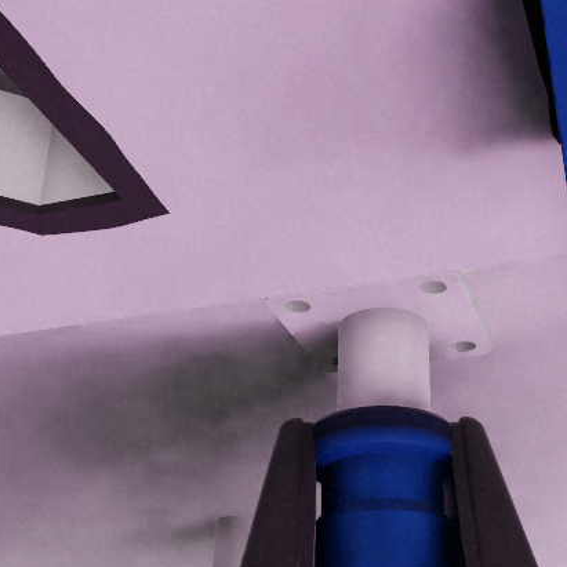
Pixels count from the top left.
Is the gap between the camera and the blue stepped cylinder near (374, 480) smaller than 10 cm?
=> Yes
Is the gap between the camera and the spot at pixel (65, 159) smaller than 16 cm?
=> Yes
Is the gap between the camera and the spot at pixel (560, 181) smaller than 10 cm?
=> Yes
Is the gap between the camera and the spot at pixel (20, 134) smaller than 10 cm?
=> Yes
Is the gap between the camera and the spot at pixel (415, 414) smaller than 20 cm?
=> Yes
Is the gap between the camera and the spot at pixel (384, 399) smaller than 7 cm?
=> No
